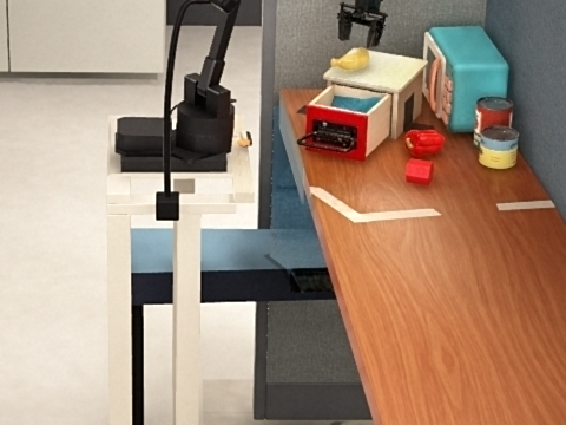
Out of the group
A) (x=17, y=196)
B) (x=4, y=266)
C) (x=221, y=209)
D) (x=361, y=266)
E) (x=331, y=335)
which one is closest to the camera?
(x=361, y=266)

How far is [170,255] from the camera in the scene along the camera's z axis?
3774 millimetres

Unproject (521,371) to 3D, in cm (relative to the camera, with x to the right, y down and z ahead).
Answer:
(34.4, 22.9, 281.5)

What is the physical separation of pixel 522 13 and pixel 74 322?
1457mm

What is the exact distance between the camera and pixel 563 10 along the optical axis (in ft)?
10.583

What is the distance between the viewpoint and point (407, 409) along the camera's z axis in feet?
8.900

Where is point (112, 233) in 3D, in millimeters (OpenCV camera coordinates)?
(-290, 35, 3331)

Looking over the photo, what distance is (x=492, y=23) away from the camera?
366.8cm

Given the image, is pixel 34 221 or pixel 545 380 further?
pixel 34 221

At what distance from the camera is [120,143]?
3.377 meters

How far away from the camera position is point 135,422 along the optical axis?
12.743ft

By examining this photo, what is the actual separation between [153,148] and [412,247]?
512 mm

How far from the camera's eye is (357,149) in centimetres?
345.0

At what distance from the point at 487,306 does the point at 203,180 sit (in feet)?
7.335

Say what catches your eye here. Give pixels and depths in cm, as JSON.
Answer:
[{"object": "white drawer cabinet", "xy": [393, 89], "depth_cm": 350.5}, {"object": "red bell pepper", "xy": [422, 139], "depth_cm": 346.9}, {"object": "yellow banana", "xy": [347, 61], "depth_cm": 354.5}]

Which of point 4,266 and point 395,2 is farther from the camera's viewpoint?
point 4,266

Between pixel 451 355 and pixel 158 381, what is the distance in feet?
4.806

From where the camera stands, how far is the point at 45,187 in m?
5.085
